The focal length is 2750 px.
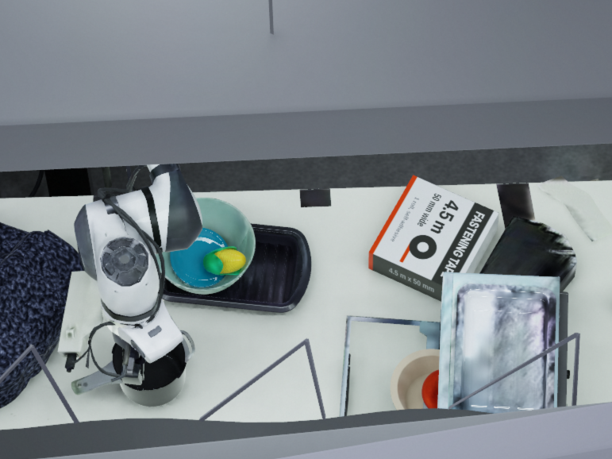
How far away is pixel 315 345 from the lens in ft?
14.344

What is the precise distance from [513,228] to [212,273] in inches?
19.24

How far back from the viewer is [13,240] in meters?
4.353

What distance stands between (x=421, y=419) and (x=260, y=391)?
1.840 m

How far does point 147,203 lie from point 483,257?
730 mm

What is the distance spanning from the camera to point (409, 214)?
173.82 inches

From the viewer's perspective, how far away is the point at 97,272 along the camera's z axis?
12.782ft

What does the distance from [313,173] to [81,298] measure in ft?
4.701

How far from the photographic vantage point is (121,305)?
12.786 ft

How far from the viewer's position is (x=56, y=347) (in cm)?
437.6

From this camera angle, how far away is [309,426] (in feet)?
8.173

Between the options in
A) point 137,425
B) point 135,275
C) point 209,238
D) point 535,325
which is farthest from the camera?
point 209,238

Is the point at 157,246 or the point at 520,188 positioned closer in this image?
the point at 157,246

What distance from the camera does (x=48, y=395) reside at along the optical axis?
14.227ft

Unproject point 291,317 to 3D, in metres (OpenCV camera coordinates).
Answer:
(-0.023, 0.140, 4.396)

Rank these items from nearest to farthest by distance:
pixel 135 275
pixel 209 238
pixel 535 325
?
pixel 135 275 → pixel 535 325 → pixel 209 238

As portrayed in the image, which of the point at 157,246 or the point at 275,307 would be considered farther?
the point at 275,307

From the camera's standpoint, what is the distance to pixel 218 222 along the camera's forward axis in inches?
174.29

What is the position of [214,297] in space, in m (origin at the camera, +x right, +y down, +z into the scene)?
(-0.146, 0.108, 4.379)

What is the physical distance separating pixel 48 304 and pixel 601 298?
2.896 ft

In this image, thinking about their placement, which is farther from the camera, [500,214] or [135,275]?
[500,214]

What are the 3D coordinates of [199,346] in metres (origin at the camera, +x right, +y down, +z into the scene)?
(-0.169, 0.187, 4.373)

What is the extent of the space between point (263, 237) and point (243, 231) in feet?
0.195
